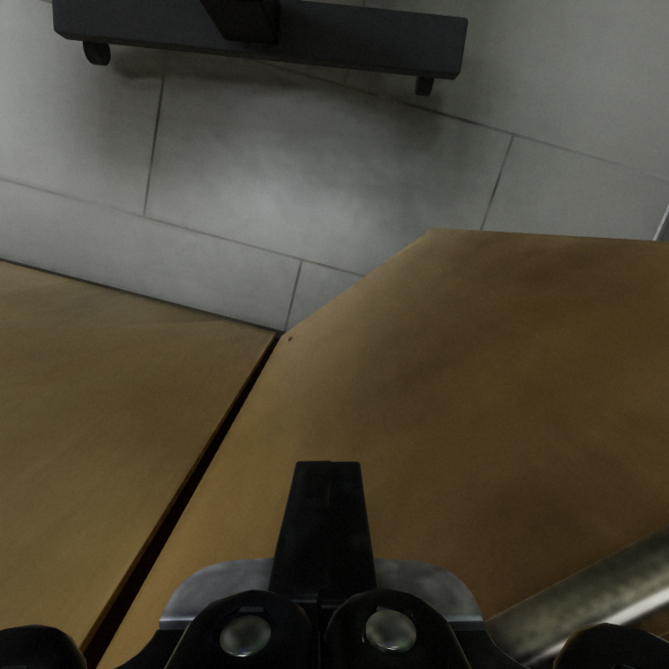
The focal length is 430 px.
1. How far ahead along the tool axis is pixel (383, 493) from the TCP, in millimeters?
72
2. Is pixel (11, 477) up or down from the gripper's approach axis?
down
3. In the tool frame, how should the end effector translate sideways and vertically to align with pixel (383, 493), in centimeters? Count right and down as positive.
2.0, 3.4
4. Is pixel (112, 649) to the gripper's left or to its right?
left
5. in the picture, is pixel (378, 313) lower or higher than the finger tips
higher
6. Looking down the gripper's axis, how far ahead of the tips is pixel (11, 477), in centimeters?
17.8
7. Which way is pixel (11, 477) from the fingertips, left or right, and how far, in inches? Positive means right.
-7.9
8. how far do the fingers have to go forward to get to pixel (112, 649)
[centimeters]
9.1
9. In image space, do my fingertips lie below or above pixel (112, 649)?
above
